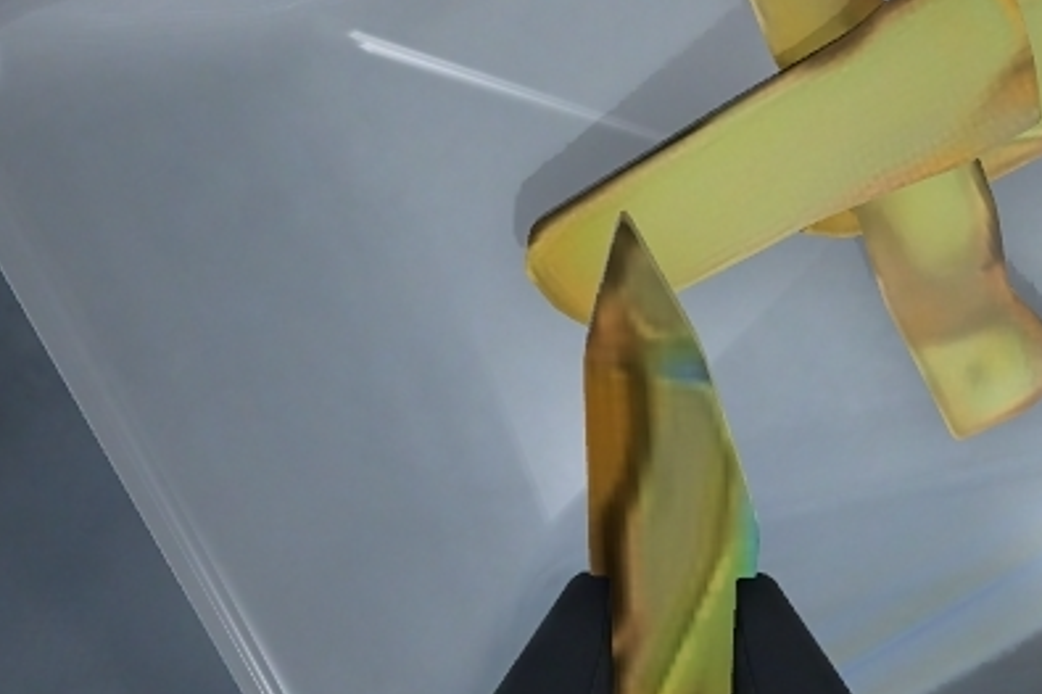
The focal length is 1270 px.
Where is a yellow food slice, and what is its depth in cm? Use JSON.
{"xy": [824, 130], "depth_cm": 17.3}
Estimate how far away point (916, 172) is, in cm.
17.4
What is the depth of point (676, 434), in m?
0.097
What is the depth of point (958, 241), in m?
0.182
